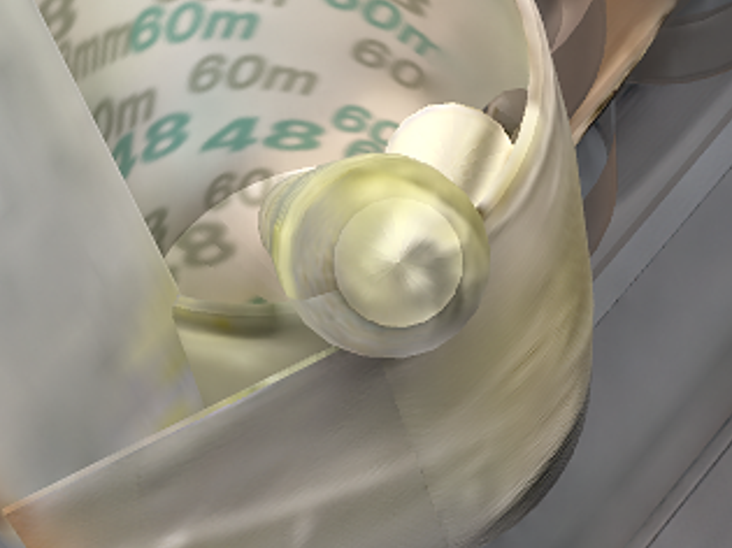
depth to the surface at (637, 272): 729 mm
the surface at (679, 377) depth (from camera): 711 mm
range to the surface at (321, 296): 255 mm
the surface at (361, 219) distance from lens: 251 mm
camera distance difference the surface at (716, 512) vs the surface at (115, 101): 291 mm
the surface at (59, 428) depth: 313 mm
